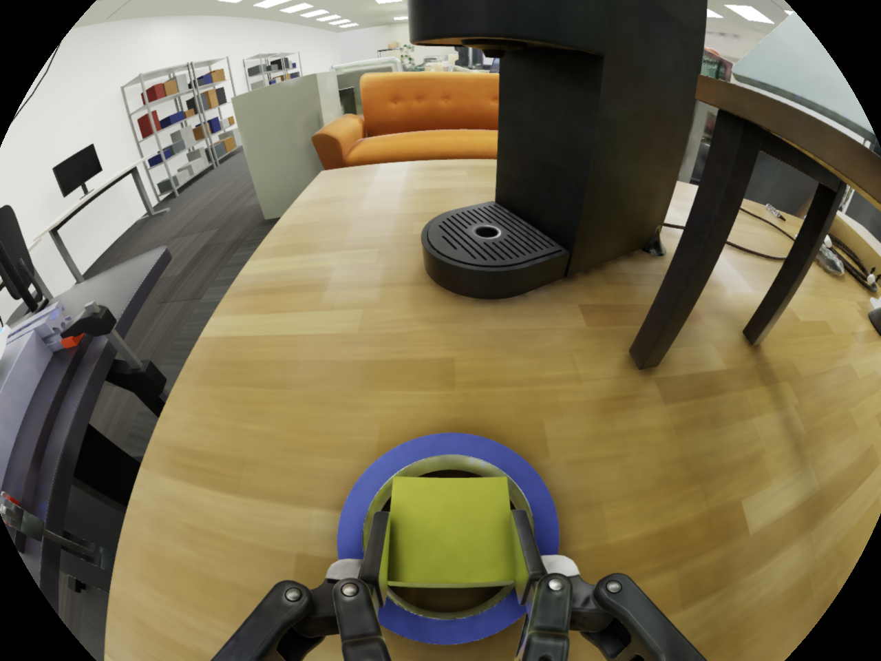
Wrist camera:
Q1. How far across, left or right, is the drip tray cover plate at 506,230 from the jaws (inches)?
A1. Right: 2.2 in

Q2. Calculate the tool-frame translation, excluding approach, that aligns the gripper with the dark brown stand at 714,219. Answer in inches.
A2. Right: 5.3 in / up: 5.4 in

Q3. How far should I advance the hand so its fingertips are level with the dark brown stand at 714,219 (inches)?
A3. 0.9 in

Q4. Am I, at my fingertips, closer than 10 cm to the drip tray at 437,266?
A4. Nope

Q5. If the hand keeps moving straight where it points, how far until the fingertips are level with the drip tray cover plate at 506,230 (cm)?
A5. 18.8 cm

